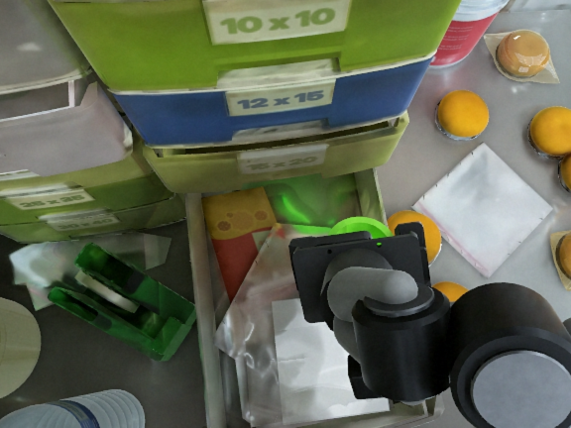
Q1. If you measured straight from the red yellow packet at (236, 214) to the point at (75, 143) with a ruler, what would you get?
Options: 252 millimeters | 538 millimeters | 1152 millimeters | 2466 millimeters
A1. 252 millimeters

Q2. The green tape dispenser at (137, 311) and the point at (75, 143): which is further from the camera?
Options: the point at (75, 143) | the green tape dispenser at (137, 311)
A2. the green tape dispenser at (137, 311)

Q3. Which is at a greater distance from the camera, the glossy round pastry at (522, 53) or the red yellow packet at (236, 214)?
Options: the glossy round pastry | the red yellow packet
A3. the glossy round pastry

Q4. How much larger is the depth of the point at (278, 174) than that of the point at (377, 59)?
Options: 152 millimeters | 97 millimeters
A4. 152 millimeters

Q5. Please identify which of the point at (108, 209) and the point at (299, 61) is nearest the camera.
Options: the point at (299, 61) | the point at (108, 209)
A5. the point at (299, 61)

